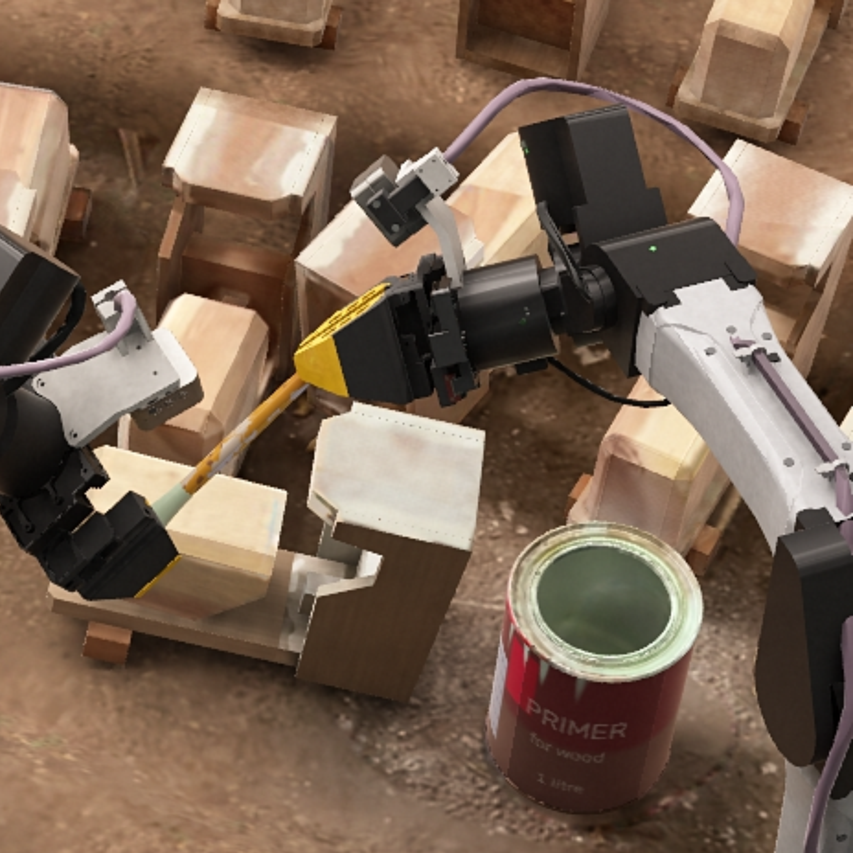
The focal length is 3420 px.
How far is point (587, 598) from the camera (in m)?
2.17
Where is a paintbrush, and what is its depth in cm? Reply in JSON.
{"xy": [247, 427], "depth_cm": 192.6}
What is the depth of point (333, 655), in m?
2.17
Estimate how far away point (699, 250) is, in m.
1.79
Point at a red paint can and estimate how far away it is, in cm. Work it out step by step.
Location: (624, 677)
Edges: (571, 814), (616, 524)
Size in the image = sqrt((616 - 571)^2 + (814 - 524)^2) = 293 px
Physical size: about 18.8 cm
Distance = focal length * physical size / size in the image = 3420 * 18.8 / 293 = 219.4 cm
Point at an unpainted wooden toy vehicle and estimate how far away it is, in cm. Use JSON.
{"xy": [734, 87], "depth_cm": 248.2}
